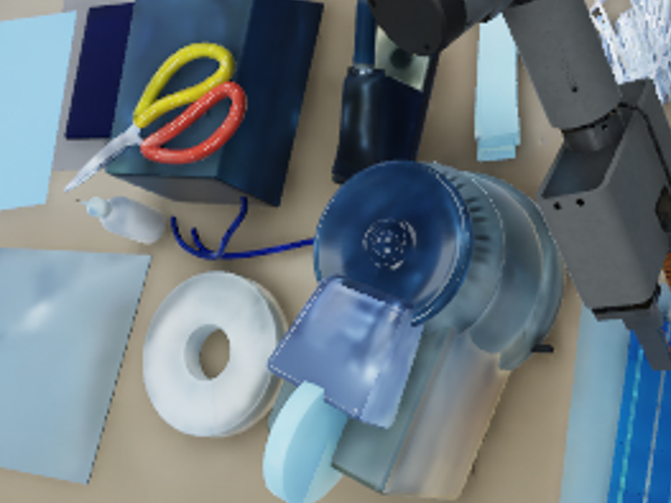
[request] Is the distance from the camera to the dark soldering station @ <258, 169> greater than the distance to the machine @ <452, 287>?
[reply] yes
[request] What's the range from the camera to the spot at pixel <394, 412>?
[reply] I'd say 27.7 inches.
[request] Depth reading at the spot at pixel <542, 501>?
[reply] I'd say 30.1 inches.
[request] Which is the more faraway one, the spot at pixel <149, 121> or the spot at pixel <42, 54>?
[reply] The spot at pixel <42, 54> is more distant.
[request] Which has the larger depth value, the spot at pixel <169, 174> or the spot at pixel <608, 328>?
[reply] The spot at pixel <169, 174>.
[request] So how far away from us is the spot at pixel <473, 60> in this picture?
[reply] About 34.5 inches from the camera.
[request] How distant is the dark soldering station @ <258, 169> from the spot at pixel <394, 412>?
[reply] Somewhere around 11.9 inches.
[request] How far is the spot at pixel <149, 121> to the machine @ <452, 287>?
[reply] Best guess: 14.4 inches.
